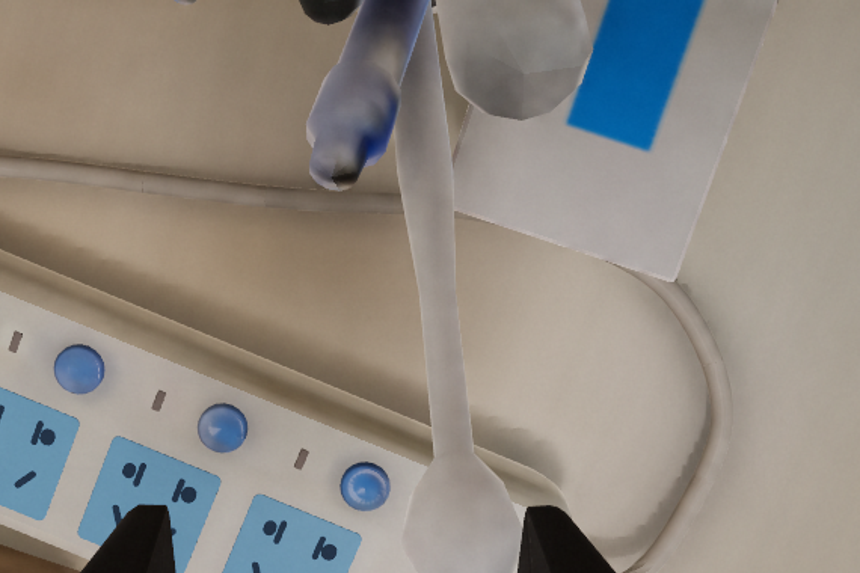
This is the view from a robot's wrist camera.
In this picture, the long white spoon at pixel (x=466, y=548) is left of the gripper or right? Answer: Right.
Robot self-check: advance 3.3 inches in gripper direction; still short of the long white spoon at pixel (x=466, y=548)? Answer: No.
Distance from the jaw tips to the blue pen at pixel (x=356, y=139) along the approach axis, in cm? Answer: 9.1 centimetres.
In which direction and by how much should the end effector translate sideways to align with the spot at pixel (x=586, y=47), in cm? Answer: 2.7 centimetres to the right.
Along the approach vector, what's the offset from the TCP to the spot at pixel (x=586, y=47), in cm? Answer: 5.1 centimetres.
